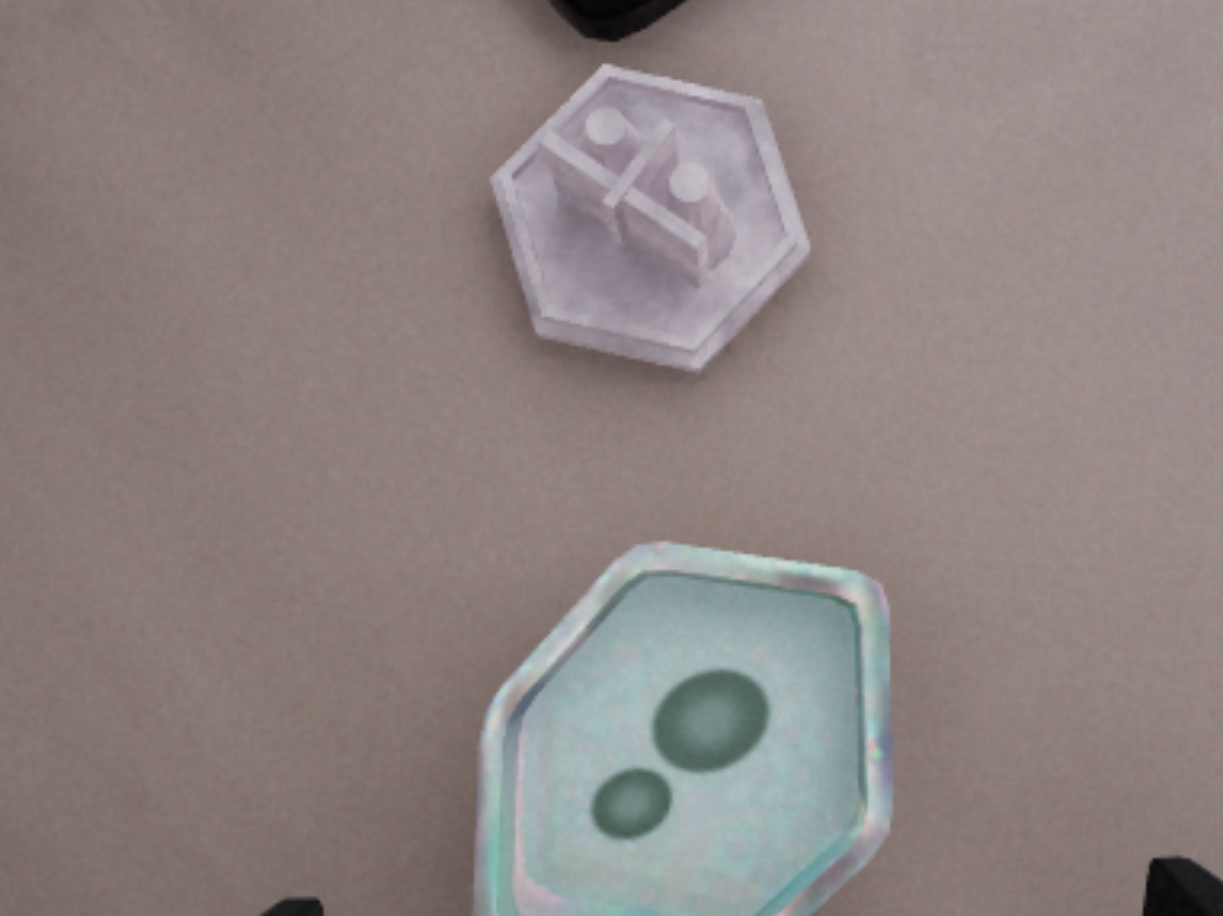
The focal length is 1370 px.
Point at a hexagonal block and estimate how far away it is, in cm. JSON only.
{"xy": [737, 706], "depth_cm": 13.8}
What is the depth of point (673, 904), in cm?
13.5
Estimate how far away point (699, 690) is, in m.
0.138
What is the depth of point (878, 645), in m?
0.133
